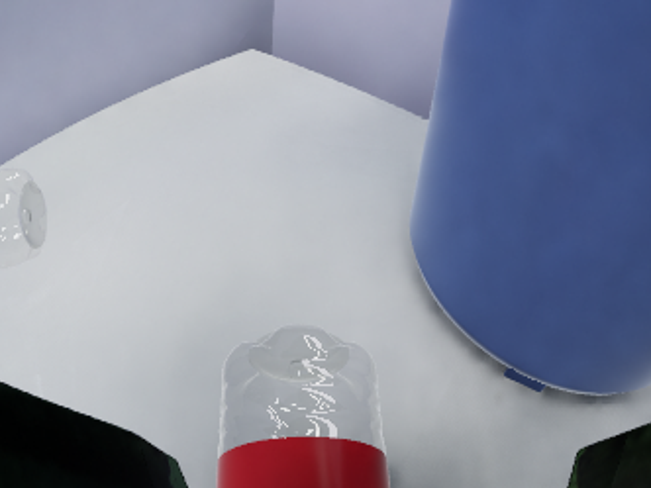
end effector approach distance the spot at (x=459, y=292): 146 millimeters
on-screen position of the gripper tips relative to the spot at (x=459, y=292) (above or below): below
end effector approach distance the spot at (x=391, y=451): 108 millimeters
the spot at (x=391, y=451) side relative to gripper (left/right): right
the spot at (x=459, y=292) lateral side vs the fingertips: right
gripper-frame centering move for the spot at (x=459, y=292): right 51 millimeters, down 12 millimeters
